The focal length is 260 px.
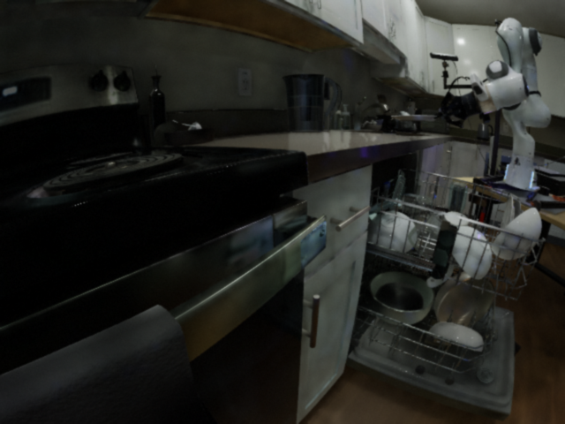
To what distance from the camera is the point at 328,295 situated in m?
0.54

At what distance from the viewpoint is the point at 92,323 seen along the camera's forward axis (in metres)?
0.14

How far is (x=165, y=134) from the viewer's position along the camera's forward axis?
620 millimetres

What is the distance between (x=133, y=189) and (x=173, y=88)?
77.0 cm

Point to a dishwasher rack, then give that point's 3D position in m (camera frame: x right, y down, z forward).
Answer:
(441, 262), at (0.396, 0.126, 0.551)

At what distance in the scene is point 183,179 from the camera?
18.7cm

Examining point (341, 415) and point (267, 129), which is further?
point (267, 129)

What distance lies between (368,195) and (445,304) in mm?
665

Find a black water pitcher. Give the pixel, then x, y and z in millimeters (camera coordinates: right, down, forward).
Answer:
(306, 116), at (105, -414, 1064)

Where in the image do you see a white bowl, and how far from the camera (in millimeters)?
(528, 225), 403 millimeters

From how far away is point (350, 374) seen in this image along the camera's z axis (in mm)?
918

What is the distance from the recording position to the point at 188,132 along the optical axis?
1.999ft

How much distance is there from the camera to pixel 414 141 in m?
0.80

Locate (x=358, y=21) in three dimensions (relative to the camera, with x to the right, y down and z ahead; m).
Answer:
(0.361, -0.899, 0.957)

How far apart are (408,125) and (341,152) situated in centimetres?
173.2

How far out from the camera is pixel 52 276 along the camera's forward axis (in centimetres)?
11.6

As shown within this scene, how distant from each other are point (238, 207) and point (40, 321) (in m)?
0.19

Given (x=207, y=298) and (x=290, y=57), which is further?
(x=290, y=57)

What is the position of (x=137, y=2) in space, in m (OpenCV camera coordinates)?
(-0.409, -0.590, 0.477)

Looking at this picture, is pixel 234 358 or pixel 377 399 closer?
pixel 234 358
